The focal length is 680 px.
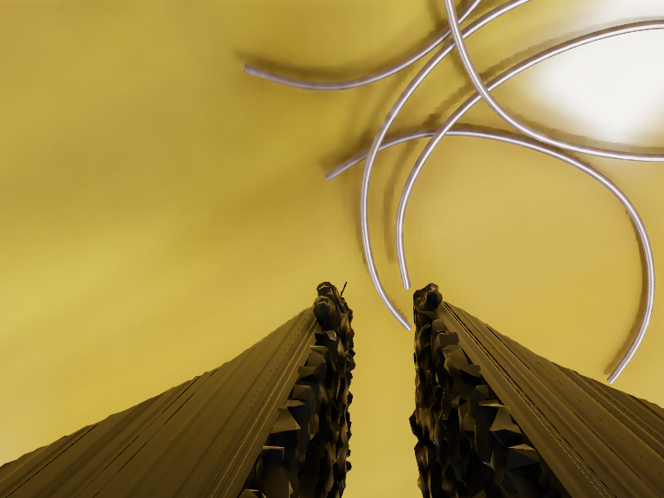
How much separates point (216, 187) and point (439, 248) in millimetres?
44

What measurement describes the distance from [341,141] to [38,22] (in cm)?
5.4

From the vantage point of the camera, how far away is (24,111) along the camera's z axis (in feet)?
0.406

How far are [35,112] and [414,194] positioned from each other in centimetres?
6.9

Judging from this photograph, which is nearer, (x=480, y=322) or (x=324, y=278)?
(x=480, y=322)

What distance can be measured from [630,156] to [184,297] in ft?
0.295

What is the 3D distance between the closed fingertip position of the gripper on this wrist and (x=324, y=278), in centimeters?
4.4

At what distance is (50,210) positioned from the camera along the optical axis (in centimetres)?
13.3

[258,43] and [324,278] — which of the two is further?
[324,278]

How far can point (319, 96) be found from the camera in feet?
0.390

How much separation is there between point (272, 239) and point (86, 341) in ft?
0.159

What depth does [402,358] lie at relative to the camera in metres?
0.146

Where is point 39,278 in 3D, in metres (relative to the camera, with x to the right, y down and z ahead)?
(-0.059, 0.006, 0.141)

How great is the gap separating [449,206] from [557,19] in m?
0.038

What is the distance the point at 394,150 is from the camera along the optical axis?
0.403 feet

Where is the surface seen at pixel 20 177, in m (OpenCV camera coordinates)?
(-0.058, -0.013, 0.130)

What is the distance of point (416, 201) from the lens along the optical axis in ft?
0.419

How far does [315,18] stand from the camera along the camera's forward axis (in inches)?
4.43

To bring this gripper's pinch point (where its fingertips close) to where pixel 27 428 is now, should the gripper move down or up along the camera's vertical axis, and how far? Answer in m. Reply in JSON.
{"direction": "down", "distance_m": 0.029}

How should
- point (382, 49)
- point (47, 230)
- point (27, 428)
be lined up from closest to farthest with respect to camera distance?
point (382, 49) < point (47, 230) < point (27, 428)

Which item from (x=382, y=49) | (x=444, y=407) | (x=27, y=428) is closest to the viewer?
(x=444, y=407)

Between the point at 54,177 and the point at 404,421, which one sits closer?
the point at 54,177

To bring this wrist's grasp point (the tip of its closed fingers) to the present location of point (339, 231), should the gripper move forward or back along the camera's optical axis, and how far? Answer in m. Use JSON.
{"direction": "forward", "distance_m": 0.037}

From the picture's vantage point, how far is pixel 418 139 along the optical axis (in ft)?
0.399

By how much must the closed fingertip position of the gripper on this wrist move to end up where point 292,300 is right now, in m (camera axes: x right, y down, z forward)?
(-0.015, -0.002, 0.045)

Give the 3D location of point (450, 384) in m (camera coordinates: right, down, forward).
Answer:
(0.011, 0.013, 0.062)

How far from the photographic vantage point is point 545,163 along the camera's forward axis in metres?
0.122
